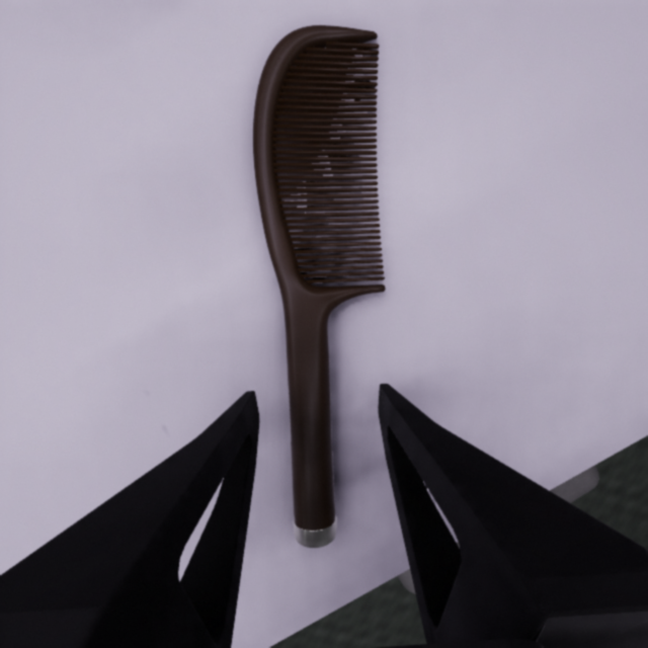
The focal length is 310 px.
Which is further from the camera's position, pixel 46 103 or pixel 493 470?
pixel 46 103

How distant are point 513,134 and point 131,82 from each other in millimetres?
162

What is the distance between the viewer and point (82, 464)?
14.1 cm

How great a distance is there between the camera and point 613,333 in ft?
0.461

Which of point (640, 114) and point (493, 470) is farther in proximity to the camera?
point (640, 114)

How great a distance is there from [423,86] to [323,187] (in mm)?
59

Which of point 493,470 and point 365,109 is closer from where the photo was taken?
point 493,470

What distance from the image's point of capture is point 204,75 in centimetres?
12.8

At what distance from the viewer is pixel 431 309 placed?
0.454ft

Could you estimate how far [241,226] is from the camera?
0.134 m

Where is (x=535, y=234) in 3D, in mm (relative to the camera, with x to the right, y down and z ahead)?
(93, -39, 137)

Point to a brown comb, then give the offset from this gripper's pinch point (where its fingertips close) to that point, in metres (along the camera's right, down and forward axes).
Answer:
(313,99), offset (-0.002, -0.119, 0.010)

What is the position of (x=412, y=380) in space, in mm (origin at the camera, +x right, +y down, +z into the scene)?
(40, 25, 141)

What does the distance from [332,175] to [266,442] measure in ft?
0.394

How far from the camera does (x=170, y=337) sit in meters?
0.137

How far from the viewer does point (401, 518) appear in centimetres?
9.3

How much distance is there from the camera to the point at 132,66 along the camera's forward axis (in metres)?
0.127

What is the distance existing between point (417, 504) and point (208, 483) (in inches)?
2.34
